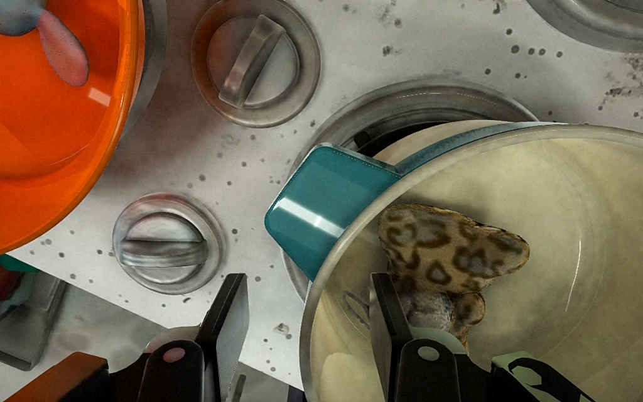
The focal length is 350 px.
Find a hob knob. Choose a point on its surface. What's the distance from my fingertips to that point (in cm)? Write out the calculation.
Where the fingertips would meet: pixel (309, 295), depth ≈ 12.7 cm
Hob knob: pixel (248, 43), depth ≈ 12.7 cm
Forward = object depth - fingertip depth = 12.7 - 12.7 = 0.0 cm
Right of the fingertips ≈ -2.2 cm
Down from the fingertips ≈ -9.0 cm
Straight-line distance = √(forward² + right² + down²) = √(0.0² + (-2.2)² + (-9.0)²) = 9.3 cm
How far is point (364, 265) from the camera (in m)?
0.151
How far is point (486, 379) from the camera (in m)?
0.079
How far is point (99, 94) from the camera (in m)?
0.134
